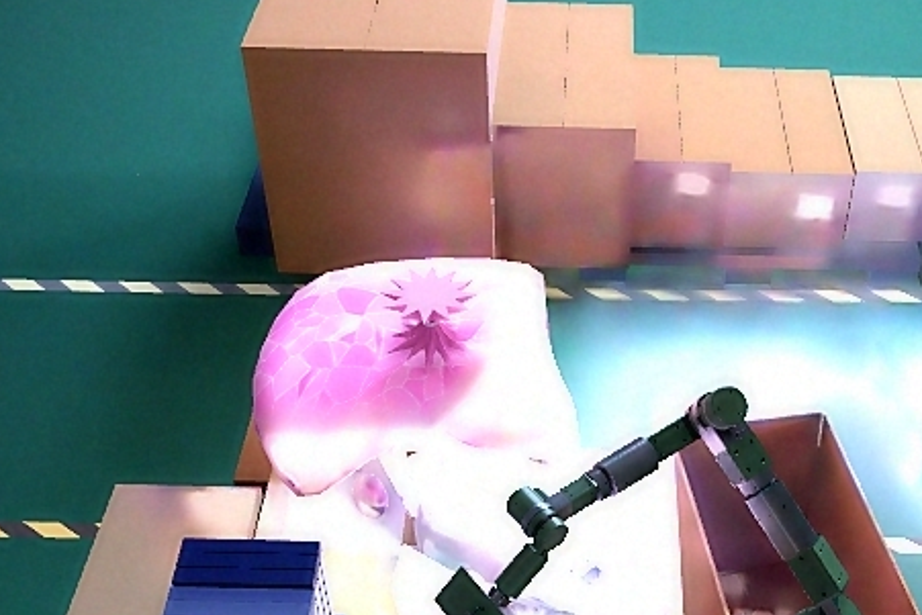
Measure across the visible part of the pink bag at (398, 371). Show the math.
Actual size ≈ 55.6 cm
Edges: (253, 392), (551, 350)
Apparent size = √((551 - 253)² + (392 - 350)²) = 301 px
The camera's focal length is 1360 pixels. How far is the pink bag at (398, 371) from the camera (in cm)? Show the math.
Depth = focal length · actual size / apparent size = 1360 · 55.6 / 301 = 251.2 cm
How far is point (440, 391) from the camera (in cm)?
250.3
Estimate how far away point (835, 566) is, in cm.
214.3
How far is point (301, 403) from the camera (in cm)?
246.2
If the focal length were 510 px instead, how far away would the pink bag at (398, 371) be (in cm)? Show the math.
Depth = focal length · actual size / apparent size = 510 · 55.6 / 301 = 94.2 cm
